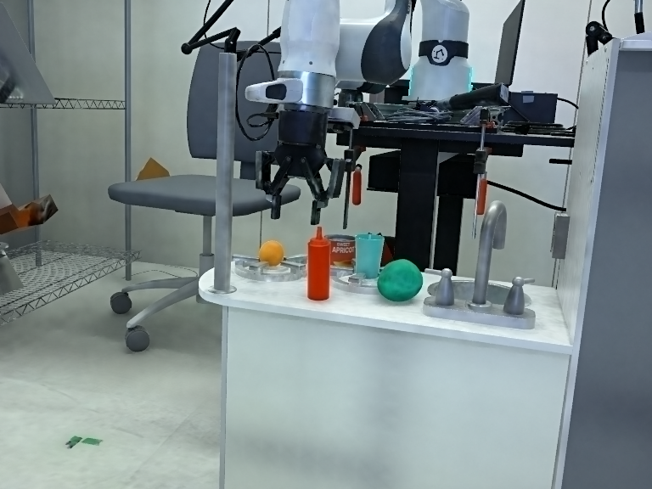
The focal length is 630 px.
Which is closest to the camera between the grey faucet at (493, 223) and the black cylinder at (491, 97)?
Options: the black cylinder | the grey faucet

the grey faucet

How far apart, point to point, are the grey faucet at (493, 223) and the faucet handle at (441, 299)?
Options: 0.13 metres | 0.07 metres

0.13 metres

How far apart, point to point, are the office chair at (199, 190) and the point at (508, 367)?
Options: 0.19 metres | 0.66 metres | 1.23 metres | 0.35 metres

1.23 metres

What's the range from the camera to the laptop at (508, 26)?
Options: 3.59 metres | 1.92 metres

1.92 metres

So how far away from us is the faucet handle at (441, 299) in this picture?
Options: 1.87 metres | 0.22 metres | 0.45 metres | 0.92 metres

0.92 metres

How far back from the lens is the orange ball at (272, 257)?
Options: 0.73 metres | 1.09 metres

1.09 metres

Find the distance between the green ball at (396, 278) and the camera.
Options: 0.55 metres | 0.95 metres

0.95 metres

In this image, is the point at (476, 56) over 1 metre away from the camera?
Options: No | Yes

Yes

